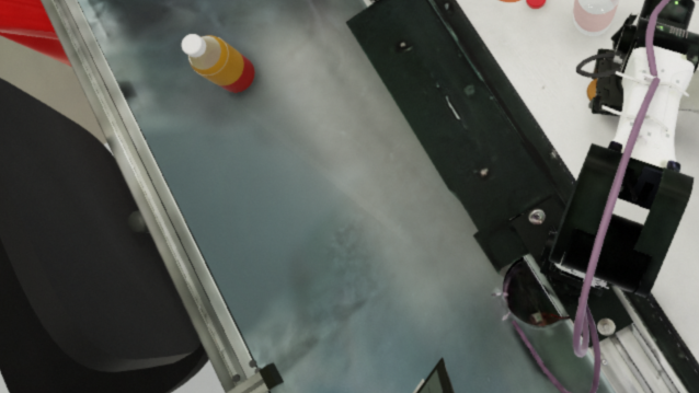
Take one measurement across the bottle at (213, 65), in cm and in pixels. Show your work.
Physical size ≈ 6.2 cm
Endpoints: (206, 78), (228, 43)
Size in the image = √((228 − 206)² + (78 − 43)²) = 41 px
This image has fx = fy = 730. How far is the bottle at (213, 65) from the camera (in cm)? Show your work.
Depth = focal length × physical size / size in the image = 730 × 6.2 / 41 = 110.4 cm
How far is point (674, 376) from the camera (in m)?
1.00
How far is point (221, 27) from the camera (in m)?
1.25
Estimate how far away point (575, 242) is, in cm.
66.7
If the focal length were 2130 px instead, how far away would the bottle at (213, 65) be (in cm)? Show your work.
Depth = focal length × physical size / size in the image = 2130 × 6.2 / 41 = 322.1 cm
